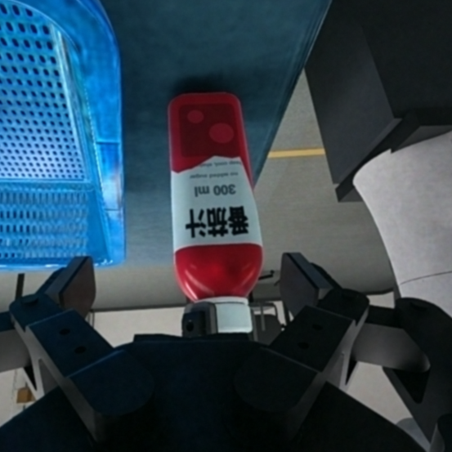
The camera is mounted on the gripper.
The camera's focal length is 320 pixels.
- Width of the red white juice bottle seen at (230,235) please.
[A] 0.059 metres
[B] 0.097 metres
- A
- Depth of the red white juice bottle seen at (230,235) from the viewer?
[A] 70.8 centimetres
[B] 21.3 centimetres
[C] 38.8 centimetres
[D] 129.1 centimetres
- B
